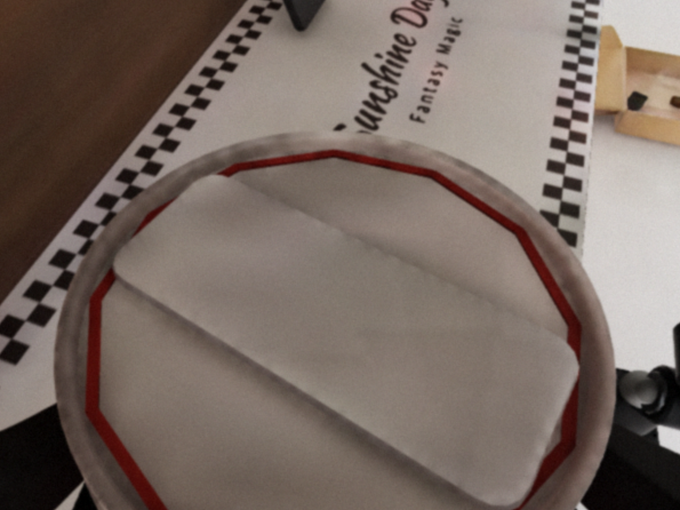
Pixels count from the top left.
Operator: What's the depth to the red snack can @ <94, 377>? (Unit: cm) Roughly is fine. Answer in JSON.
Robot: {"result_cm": 7}
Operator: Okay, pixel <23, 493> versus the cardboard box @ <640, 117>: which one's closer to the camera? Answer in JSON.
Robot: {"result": "pixel <23, 493>"}
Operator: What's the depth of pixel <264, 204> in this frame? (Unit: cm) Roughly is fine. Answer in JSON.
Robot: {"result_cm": 8}
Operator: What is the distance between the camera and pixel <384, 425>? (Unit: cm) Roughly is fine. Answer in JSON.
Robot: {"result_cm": 6}
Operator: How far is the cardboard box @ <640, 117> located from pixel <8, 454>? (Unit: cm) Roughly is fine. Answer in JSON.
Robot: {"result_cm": 203}
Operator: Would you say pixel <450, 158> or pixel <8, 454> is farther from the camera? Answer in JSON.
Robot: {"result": "pixel <450, 158>"}
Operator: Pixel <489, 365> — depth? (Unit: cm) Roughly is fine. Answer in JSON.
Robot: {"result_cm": 7}
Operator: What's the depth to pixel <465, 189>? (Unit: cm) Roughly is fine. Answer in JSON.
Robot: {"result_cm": 9}
